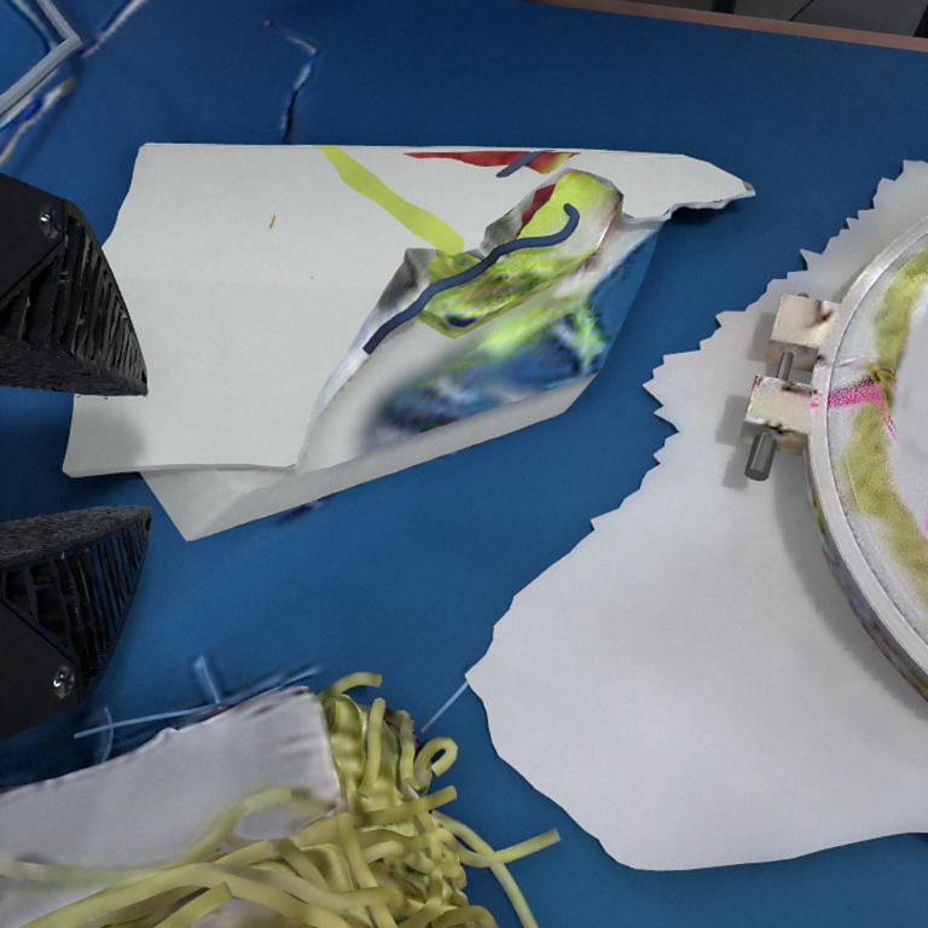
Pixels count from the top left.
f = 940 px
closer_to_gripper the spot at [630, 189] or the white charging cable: The white charging cable.
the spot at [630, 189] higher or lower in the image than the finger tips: Higher.
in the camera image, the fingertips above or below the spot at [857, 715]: Above.
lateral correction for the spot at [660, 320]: Right 4.5 inches.
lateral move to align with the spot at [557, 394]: Right 3.5 inches.
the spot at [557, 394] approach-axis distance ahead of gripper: 1.5 inches.
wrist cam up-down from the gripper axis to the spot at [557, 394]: Up 0.5 inches.
